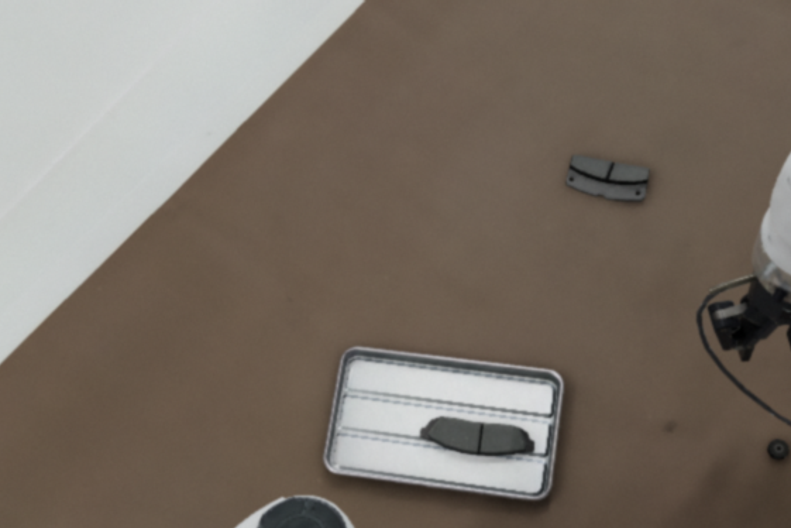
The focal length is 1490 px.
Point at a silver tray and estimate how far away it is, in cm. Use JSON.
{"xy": [387, 408], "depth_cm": 158.2}
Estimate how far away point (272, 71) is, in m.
1.753
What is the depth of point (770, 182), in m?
1.643
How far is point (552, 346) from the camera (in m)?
1.598
